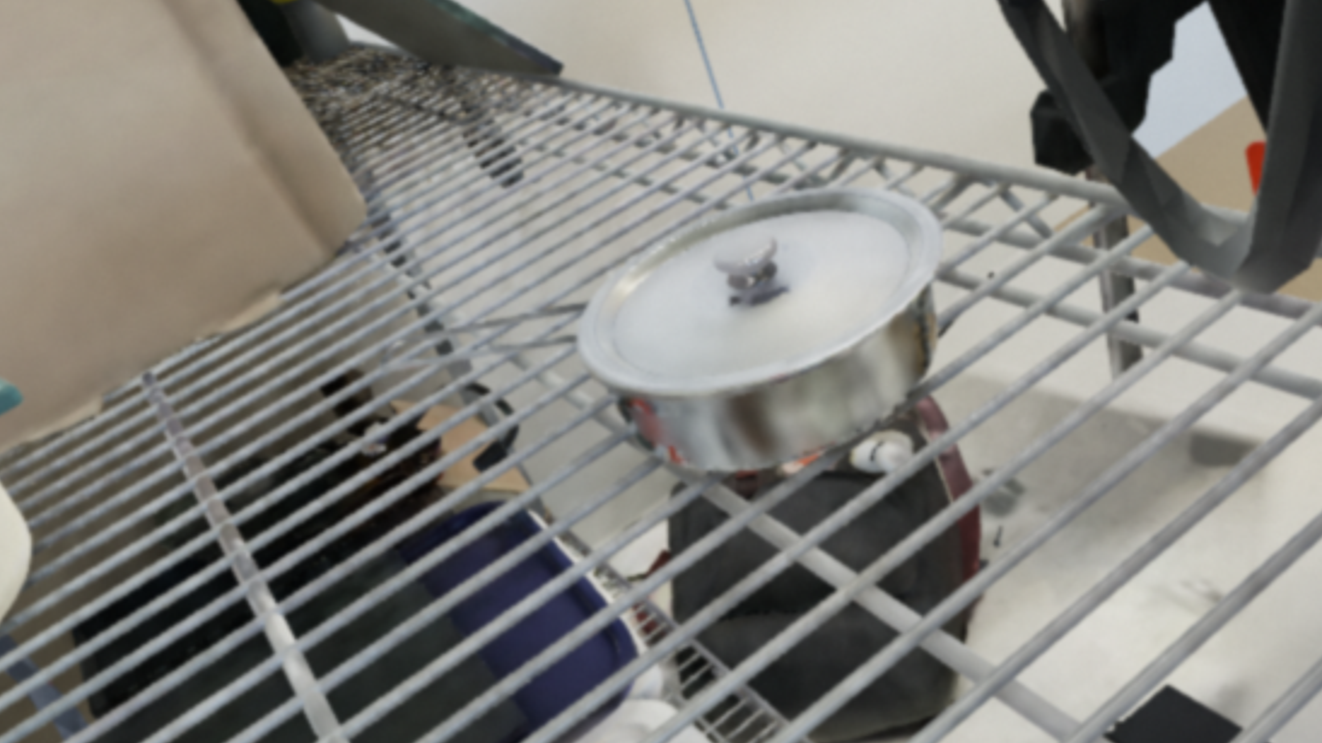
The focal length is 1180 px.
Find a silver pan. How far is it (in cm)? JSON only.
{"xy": [749, 437], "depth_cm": 28.2}
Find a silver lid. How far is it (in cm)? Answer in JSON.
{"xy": [787, 278], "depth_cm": 29.9}
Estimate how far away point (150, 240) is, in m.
0.50
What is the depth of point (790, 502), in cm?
116.5
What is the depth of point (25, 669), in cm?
109.6
